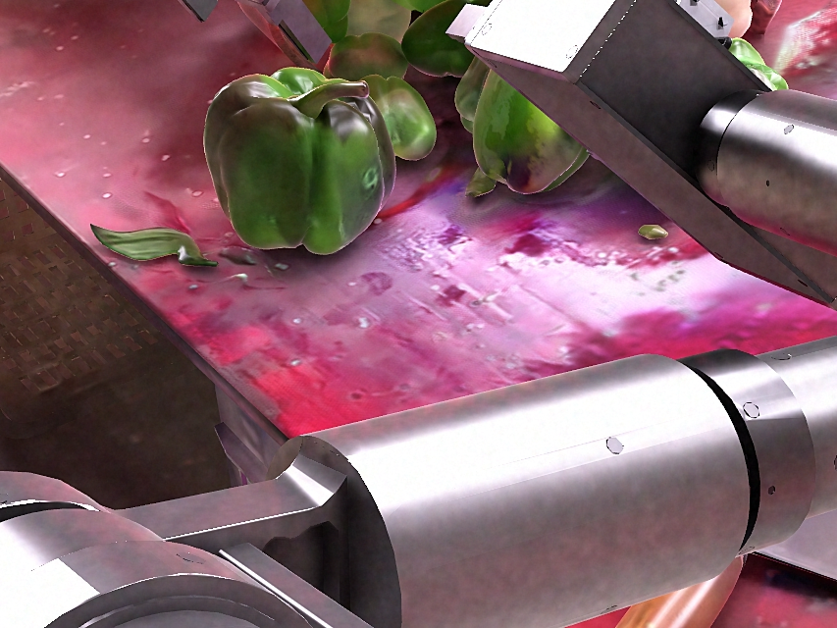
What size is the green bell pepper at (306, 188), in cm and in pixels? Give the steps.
Actual span ≈ 10.8 cm
Endpoints: (280, 68), (321, 254)
Span in pixels = √((321 − 280)² + (254 − 68)²) = 190 px
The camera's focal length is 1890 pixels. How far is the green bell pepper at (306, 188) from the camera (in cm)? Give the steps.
Depth = focal length × actual span ÷ span in pixels = 1890 × 10.8 ÷ 190 = 107.4 cm
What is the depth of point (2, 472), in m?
0.389
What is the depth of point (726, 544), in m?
0.458
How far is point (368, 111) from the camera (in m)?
1.071
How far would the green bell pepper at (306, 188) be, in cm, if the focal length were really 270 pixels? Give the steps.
Depth = focal length × actual span ÷ span in pixels = 270 × 10.8 ÷ 190 = 15.3 cm
